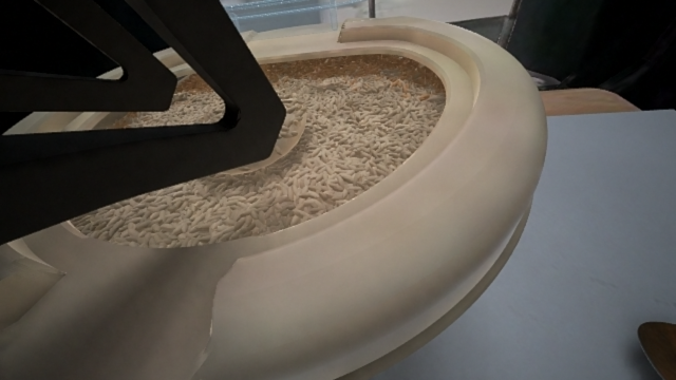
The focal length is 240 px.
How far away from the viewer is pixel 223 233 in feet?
0.219

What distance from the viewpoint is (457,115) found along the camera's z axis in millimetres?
73

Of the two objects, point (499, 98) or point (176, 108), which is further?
point (176, 108)

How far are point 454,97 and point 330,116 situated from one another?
50 mm

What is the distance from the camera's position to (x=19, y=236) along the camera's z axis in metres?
0.029

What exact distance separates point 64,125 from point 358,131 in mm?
121

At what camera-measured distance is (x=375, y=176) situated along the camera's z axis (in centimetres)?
7.5

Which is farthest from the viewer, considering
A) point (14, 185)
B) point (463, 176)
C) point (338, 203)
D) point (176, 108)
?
point (176, 108)

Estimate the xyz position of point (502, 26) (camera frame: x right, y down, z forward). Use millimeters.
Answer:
(903, -897, 1345)

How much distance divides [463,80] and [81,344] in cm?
11.8

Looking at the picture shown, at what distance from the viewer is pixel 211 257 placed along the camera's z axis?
4.9cm

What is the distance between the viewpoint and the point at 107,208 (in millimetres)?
80

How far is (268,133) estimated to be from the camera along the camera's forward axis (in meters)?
0.061

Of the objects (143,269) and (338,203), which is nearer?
(143,269)

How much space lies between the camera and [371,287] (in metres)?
0.037

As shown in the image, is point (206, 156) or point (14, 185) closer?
point (14, 185)

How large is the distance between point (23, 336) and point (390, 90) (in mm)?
131

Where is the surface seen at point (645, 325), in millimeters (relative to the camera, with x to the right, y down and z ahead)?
(172, 76, 136)

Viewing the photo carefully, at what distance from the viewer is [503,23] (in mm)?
1335

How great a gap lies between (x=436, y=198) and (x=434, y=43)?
3.79 inches

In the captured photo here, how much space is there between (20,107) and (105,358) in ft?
0.266

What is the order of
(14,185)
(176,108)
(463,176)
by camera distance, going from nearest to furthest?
1. (14,185)
2. (463,176)
3. (176,108)

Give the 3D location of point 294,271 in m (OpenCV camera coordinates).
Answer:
(-0.007, 0.013, 0.038)
